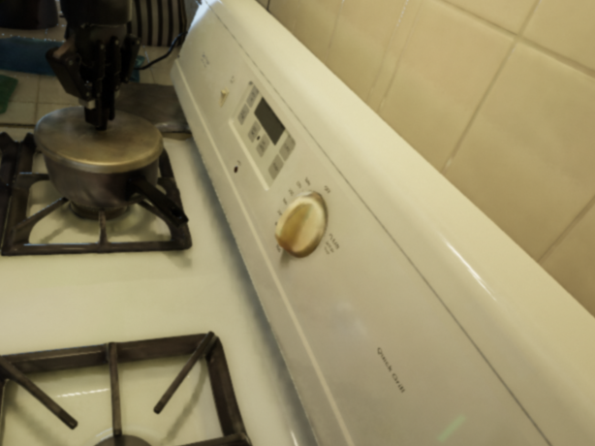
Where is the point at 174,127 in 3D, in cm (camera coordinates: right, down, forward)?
(-22.7, -17.2, 78.4)

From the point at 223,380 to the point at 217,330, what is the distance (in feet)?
0.23

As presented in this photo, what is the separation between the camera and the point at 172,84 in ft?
3.13

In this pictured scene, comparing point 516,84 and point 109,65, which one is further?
point 109,65

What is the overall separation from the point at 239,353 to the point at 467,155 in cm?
30.1

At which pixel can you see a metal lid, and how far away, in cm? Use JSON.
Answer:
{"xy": [139, 134], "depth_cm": 58.1}

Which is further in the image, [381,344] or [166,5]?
[166,5]

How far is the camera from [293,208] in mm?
336

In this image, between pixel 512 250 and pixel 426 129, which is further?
pixel 426 129

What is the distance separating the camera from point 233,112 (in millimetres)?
505

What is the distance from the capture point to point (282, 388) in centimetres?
44.2

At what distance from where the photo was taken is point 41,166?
664 millimetres

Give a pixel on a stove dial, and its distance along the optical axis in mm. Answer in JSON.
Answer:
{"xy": [302, 233], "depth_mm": 342}

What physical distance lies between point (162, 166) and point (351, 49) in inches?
14.67

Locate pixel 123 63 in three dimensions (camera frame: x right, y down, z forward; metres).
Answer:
(-0.228, -0.205, 0.558)

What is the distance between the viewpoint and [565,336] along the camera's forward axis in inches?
8.04

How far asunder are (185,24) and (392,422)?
1146mm

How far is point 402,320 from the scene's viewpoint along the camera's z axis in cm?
25.8

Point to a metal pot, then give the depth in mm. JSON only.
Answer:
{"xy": [70, 184], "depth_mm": 524}

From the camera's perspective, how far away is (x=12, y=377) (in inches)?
13.76
